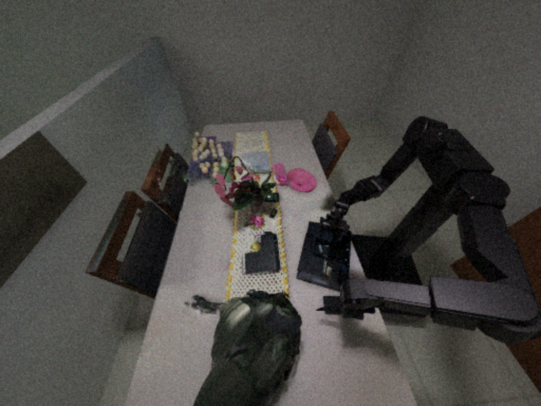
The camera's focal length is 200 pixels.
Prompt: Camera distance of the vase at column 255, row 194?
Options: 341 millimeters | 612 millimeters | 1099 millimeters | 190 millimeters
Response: 1099 millimeters

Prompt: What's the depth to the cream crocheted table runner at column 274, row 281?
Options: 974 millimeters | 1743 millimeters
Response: 974 millimeters

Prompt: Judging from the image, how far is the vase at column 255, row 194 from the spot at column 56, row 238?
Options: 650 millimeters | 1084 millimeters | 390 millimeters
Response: 1084 millimeters

